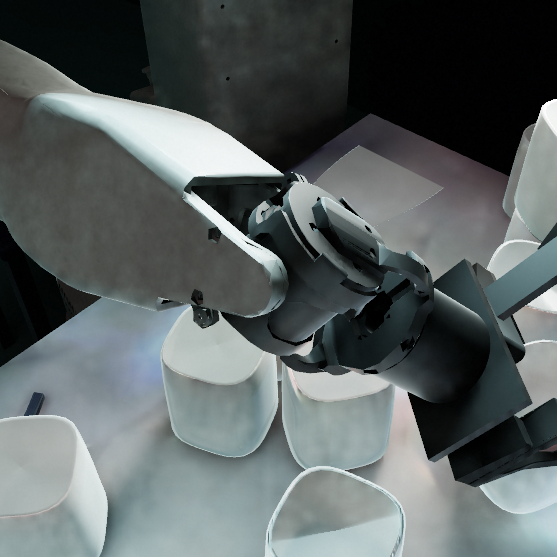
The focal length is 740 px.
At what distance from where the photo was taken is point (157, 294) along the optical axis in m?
0.344

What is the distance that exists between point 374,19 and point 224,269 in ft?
6.003

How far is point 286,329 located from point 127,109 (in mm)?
140

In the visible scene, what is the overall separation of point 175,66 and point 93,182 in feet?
1.603

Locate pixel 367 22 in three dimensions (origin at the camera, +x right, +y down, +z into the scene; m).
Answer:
(0.240, -0.689, 2.018)

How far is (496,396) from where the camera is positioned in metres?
0.387

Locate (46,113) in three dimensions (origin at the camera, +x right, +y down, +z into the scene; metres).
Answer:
(-0.115, -0.082, 0.368)

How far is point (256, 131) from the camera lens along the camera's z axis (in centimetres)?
82.8

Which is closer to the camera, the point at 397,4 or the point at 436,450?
the point at 436,450

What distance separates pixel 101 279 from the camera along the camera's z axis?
360mm

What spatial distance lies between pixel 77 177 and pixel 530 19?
157.5 centimetres

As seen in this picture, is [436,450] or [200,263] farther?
[436,450]

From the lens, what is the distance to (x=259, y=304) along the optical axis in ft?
1.036

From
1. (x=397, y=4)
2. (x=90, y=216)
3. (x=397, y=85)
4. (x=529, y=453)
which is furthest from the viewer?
(x=397, y=85)

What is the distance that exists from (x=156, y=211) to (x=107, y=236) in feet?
0.108

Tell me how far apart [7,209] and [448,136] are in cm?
178.0

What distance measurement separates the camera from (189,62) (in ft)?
2.521

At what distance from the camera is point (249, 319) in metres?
0.340

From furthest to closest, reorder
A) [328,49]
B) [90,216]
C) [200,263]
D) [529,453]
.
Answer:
[328,49]
[529,453]
[90,216]
[200,263]

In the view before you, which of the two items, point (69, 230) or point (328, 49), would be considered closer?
point (69, 230)

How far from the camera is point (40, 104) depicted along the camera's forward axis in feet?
1.220

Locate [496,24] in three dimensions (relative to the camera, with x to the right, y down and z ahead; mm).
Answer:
(508, -592, 1752)

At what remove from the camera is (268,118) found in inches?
32.53
